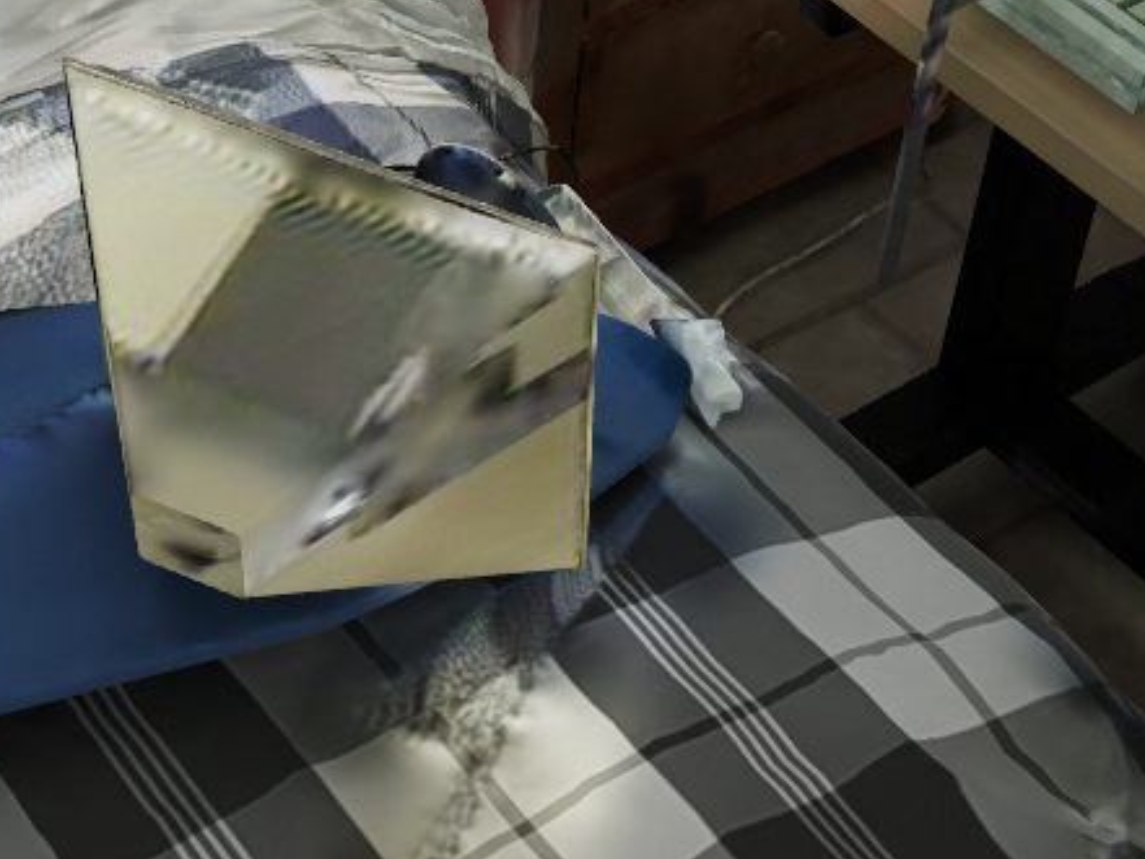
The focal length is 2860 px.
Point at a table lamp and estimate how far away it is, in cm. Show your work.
Pixel: (234, 276)
Edges: (101, 331), (599, 289)
Apparent size = sqrt((599 - 101)^2 + (331 - 289)^2) = 500 px
Real size ≈ 24.8 cm
Distance from the camera = focal length * real size / apparent size = 2860 * 24.8 / 500 = 141.9 cm
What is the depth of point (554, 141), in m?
2.61
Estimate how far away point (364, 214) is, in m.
1.42
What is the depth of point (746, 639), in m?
1.60
